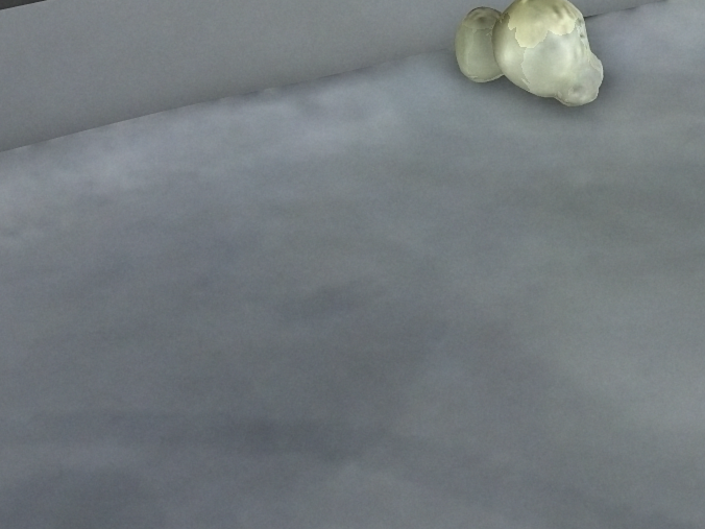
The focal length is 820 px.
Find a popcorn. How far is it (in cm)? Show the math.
Pixel: (516, 44)
Opposite edges: (460, 23), (599, 59)
Apparent size = √((599 − 460)² + (59 − 23)²) = 144 px
True size ≈ 1.9 cm
Depth = focal length × true size ÷ apparent size = 820 × 1.9 ÷ 144 = 10.8 cm
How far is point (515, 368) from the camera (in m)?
0.070
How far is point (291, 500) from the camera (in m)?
0.060
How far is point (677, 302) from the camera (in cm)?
7.5
